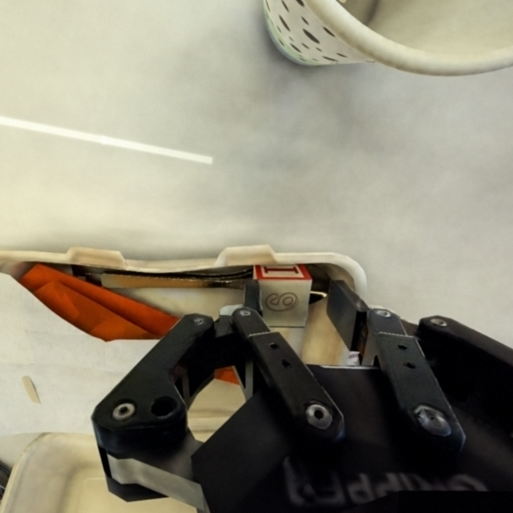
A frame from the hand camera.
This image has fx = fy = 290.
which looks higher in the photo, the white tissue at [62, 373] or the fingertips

the fingertips

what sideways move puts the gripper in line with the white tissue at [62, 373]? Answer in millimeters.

left: 153

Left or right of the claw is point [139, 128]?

left

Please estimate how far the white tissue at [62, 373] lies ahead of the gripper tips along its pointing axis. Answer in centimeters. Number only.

1.1

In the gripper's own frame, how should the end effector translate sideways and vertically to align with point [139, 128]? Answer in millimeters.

left: 86, then up: 89

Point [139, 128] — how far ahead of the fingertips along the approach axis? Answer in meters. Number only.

0.026

